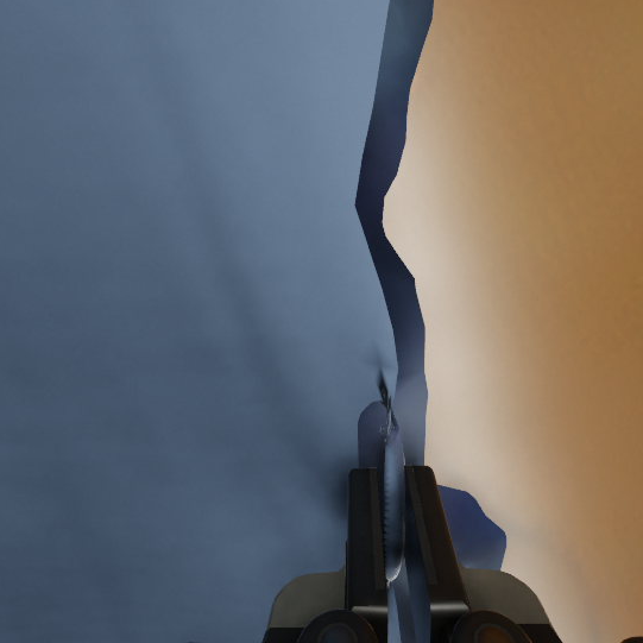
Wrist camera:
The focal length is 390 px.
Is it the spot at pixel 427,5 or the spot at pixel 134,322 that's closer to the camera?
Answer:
the spot at pixel 427,5
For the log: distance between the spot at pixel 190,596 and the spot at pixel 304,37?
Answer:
153 mm
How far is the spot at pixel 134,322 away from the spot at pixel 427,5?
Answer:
110 mm
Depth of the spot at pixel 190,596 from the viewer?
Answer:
124 mm
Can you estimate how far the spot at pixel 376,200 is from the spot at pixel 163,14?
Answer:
70 mm
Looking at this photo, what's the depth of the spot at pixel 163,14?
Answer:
92 mm
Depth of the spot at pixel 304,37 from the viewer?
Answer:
88 mm
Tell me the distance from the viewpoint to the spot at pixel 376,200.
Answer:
96 mm
